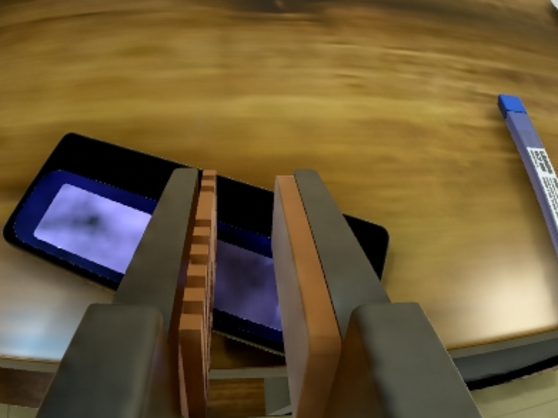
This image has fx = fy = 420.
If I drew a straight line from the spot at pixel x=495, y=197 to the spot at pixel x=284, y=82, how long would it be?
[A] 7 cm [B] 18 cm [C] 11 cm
A
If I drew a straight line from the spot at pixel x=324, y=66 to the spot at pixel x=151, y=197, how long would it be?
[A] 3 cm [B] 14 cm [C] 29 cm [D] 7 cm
D
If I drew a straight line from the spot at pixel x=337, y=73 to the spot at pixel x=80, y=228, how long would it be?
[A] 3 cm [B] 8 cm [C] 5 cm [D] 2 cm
B
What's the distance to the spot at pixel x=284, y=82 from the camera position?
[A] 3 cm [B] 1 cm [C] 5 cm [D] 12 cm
D
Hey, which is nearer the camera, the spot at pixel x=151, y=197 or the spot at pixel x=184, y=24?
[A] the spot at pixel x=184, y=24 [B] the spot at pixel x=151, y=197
B
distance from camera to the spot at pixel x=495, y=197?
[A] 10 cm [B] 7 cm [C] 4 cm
A
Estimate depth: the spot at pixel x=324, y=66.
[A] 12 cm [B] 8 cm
A
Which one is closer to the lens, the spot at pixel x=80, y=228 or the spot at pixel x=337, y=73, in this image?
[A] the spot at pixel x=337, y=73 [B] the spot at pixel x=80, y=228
B
